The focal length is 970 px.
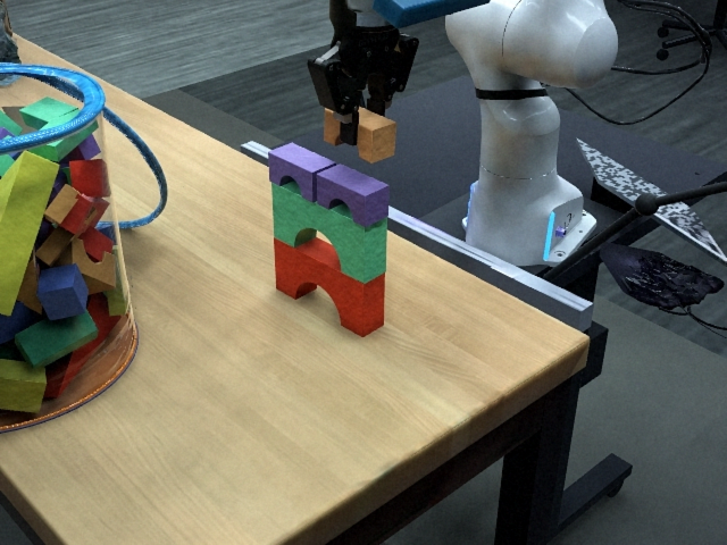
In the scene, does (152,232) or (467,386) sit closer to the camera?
(467,386)

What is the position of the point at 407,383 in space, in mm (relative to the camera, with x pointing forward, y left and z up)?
(1036, -47, -119)

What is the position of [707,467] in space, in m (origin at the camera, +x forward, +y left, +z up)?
(2.353, -0.838, -0.475)

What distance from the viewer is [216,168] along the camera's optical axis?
4.852 ft

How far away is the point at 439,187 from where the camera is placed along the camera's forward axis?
1668mm

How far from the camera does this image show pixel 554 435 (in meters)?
1.17

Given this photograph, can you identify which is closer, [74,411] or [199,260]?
[74,411]

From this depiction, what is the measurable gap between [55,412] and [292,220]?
334 millimetres

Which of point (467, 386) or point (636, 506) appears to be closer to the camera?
point (467, 386)

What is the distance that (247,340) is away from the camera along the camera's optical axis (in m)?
1.10

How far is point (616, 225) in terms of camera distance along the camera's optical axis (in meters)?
1.24

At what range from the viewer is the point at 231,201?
1388mm

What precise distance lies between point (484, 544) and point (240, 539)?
139.6 cm

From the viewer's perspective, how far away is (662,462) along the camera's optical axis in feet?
7.76

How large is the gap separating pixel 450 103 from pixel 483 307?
91.7 cm

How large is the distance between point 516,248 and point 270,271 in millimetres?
394

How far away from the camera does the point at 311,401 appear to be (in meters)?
1.01
